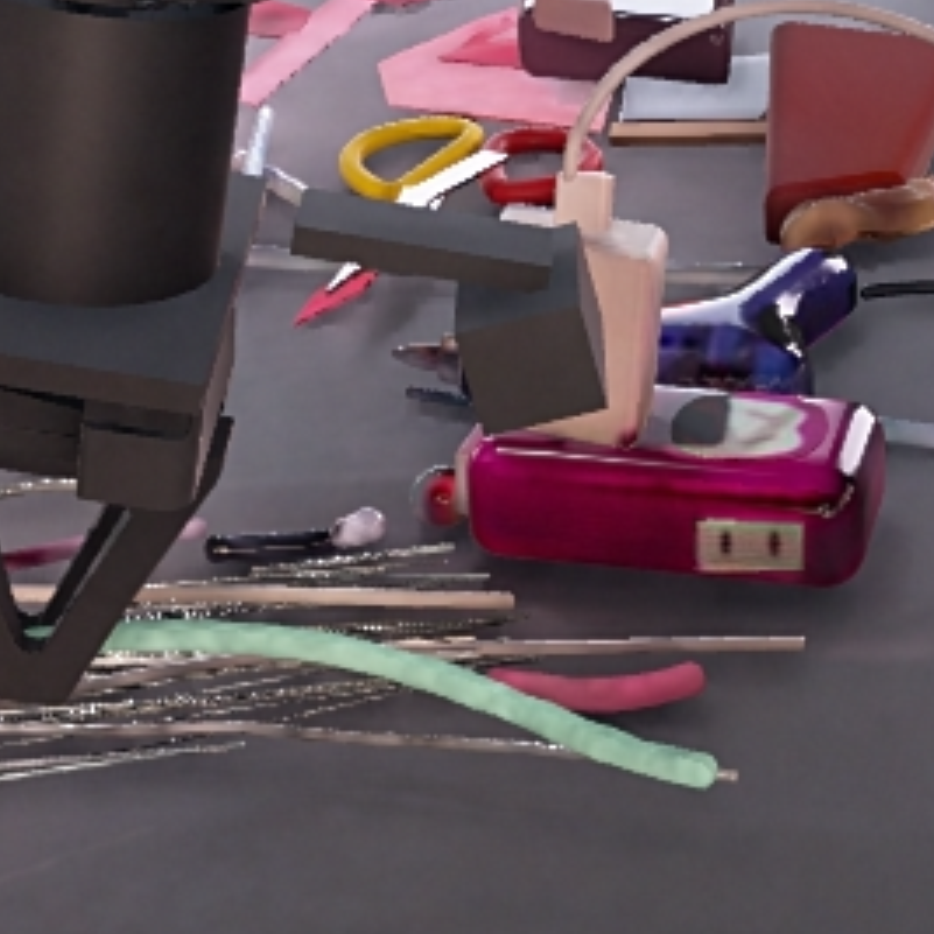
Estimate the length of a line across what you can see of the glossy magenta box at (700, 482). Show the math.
True size ~ 11.3 cm
Opposite edges: (454, 462), (881, 498)
Apparent size = sqrt((881 - 454)**2 + (498 - 462)**2) = 429 px
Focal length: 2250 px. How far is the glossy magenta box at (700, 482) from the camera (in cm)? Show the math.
Distance = focal length * true size / apparent size = 2250 * 11.3 / 429 = 59.3 cm
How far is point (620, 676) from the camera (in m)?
0.538
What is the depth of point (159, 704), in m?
0.531
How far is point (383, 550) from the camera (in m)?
0.615
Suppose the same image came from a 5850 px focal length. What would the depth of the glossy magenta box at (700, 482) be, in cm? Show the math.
Distance = focal length * true size / apparent size = 5850 * 11.3 / 429 = 154.1 cm
